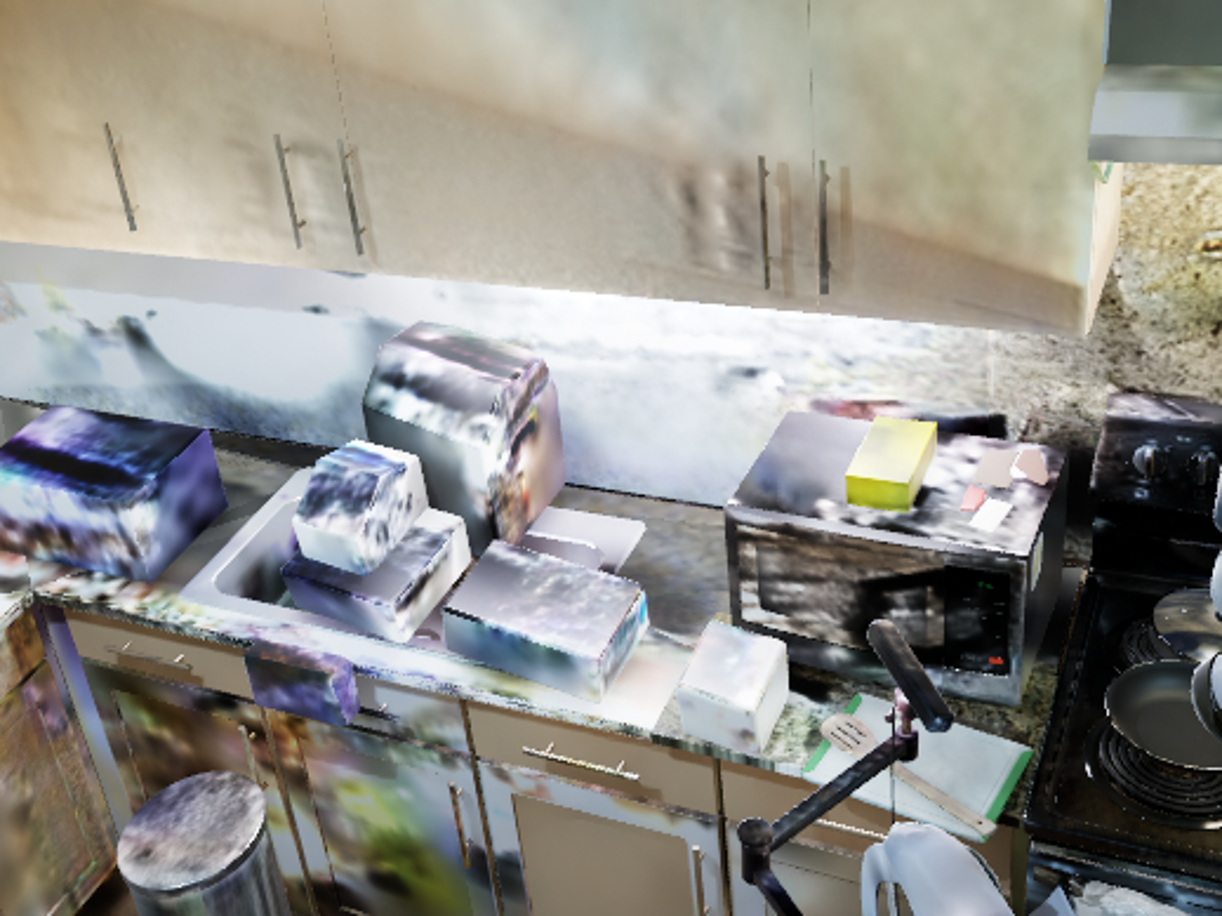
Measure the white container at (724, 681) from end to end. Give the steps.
True size ≈ 18.1 cm
Opposite edges: (713, 743), (752, 631)
Apparent size = √((752 - 713)² + (743 - 631)²) = 119 px
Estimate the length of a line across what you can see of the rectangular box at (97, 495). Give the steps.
True size ≈ 32.8 cm
Opposite edges: (86, 569), (111, 412)
Apparent size = √((111 - 86)² + (569 - 412)²) = 159 px
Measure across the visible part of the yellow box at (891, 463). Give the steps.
True size ≈ 10.5 cm
Opposite edges: (859, 449), (925, 479)
Apparent size = √((925 - 859)² + (479 - 449)²) = 72 px
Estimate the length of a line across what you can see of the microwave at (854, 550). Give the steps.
True size ≈ 52.0 cm
Opposite edges: (725, 532), (1061, 580)
Apparent size = √((1061 - 725)² + (580 - 532)²) = 339 px
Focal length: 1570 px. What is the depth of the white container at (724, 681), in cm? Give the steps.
Distance from the camera = focal length · true size / apparent size = 1570 · 18.1 / 119 = 238.8 cm
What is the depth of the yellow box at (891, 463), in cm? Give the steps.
Distance from the camera = focal length · true size / apparent size = 1570 · 10.5 / 72 = 229.0 cm
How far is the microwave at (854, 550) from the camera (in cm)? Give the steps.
Distance from the camera = focal length · true size / apparent size = 1570 · 52.0 / 339 = 240.8 cm
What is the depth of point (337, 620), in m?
2.711
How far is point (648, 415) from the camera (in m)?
2.854
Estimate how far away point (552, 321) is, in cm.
284.7
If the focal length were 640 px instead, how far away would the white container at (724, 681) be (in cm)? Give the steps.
Distance from the camera = focal length · true size / apparent size = 640 · 18.1 / 119 = 97.3 cm
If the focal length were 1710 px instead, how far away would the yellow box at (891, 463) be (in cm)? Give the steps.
Distance from the camera = focal length · true size / apparent size = 1710 · 10.5 / 72 = 249.4 cm
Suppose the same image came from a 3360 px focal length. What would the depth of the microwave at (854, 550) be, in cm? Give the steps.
Distance from the camera = focal length · true size / apparent size = 3360 · 52.0 / 339 = 515.4 cm
